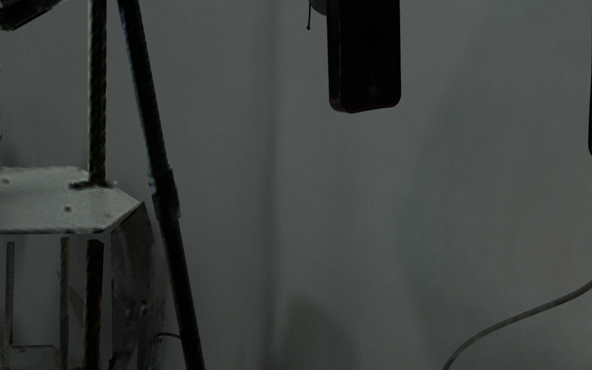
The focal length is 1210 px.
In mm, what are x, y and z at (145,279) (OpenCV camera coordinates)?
(-224, 140, 1795)

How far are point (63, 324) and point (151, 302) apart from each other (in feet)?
1.40

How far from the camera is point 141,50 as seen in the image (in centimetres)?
139.4

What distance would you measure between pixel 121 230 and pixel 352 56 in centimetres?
144.3

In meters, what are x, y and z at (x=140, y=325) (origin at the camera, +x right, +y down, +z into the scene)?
(-0.192, 0.173, 1.489)

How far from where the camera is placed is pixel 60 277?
6.051 ft

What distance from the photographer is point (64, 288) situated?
184.6 centimetres

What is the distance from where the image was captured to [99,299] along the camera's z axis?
1939 millimetres

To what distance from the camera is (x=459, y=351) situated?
1.19 m

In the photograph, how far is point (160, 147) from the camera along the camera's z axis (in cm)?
143.7

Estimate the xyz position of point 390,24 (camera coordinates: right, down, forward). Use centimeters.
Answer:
(2.6, -4.5, 33.9)

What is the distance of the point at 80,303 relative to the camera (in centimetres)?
200.4

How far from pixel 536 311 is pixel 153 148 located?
53.8cm

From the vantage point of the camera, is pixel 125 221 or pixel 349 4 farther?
pixel 125 221

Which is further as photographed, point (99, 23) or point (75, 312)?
point (75, 312)

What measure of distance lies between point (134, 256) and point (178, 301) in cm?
28.4

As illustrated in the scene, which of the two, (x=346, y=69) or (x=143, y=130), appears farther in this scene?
(x=143, y=130)

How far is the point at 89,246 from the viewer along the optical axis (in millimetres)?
1910

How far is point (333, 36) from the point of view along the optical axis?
1.086 ft

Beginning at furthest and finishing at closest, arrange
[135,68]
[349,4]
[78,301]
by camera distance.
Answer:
[78,301]
[135,68]
[349,4]

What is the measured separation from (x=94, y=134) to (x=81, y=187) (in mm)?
81

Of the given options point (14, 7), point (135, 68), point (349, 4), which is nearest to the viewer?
point (349, 4)

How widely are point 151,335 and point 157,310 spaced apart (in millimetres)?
81
